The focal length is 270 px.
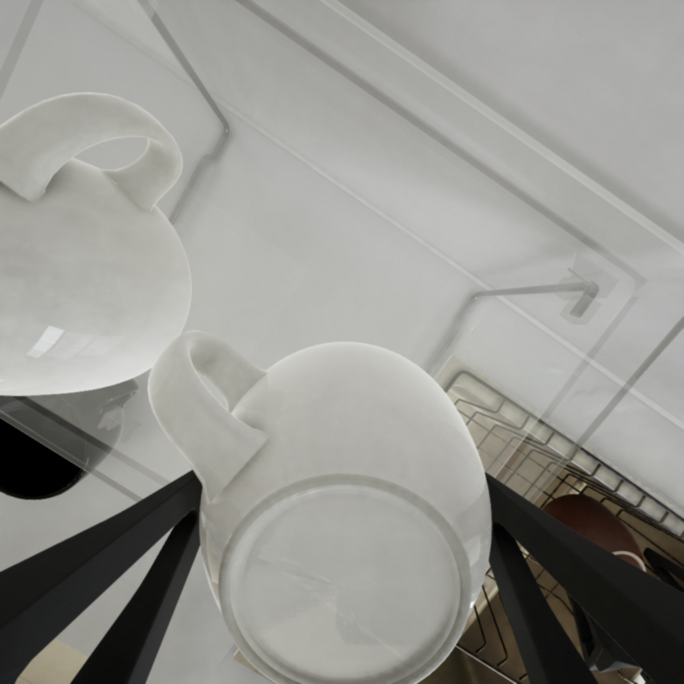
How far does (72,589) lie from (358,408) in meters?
0.063

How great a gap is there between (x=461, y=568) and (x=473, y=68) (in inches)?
6.21

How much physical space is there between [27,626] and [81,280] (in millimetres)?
86

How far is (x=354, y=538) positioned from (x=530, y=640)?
2.21 inches

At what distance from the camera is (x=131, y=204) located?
0.360 feet

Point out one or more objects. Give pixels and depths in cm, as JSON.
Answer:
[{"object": "dark wire sink rack", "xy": [664, 518], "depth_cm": 28.7}, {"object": "white mug", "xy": [294, 535], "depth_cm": 6.2}]

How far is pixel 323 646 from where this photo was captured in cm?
6.5

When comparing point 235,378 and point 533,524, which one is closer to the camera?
point 533,524

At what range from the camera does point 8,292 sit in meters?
0.078

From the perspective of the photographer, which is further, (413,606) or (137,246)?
(137,246)

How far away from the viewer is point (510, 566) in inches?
3.17

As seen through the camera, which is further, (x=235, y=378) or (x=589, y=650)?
(x=589, y=650)

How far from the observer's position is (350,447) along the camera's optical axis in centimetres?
6.4

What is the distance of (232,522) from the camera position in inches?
2.50

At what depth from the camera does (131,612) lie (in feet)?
0.236

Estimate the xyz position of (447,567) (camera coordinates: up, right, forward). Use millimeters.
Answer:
(-51, 24, 63)

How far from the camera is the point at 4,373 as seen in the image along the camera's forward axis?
8.7 cm

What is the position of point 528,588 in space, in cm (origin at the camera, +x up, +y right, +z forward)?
(-6.9, 5.2, 7.7)
